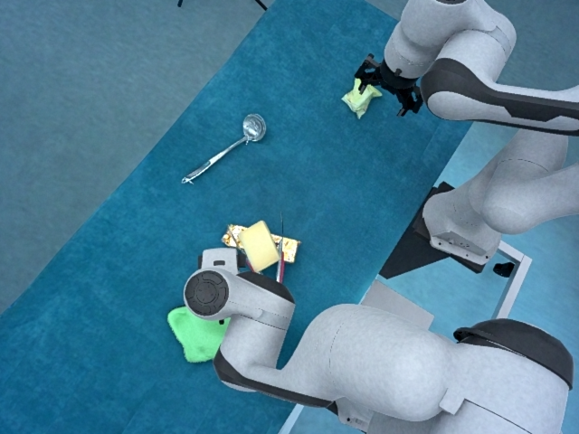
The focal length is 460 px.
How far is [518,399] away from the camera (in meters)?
0.437

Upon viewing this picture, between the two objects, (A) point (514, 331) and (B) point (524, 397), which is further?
(A) point (514, 331)

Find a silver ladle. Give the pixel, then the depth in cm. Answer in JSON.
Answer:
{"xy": [257, 129], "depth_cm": 124.6}

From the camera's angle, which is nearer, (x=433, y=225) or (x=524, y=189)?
(x=524, y=189)

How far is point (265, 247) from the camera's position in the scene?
1.090m

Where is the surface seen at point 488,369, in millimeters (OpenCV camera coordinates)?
(198, 152, 458)

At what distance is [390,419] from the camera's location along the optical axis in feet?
2.378

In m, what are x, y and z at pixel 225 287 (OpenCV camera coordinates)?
(-0.097, 0.106, 0.699)

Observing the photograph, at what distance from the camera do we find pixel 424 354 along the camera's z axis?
0.455 metres

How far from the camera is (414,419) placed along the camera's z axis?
460 millimetres

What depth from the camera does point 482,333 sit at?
1.569 feet

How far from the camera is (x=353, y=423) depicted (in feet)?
3.524

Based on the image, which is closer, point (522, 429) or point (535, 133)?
point (522, 429)

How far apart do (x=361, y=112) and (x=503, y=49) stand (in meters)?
0.635

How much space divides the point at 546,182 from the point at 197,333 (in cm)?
78.4

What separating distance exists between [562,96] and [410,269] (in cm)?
98.4

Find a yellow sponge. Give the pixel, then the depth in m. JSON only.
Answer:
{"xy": [261, 254], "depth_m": 1.091}

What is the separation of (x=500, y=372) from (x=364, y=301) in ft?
4.287

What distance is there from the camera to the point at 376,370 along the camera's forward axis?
0.465m
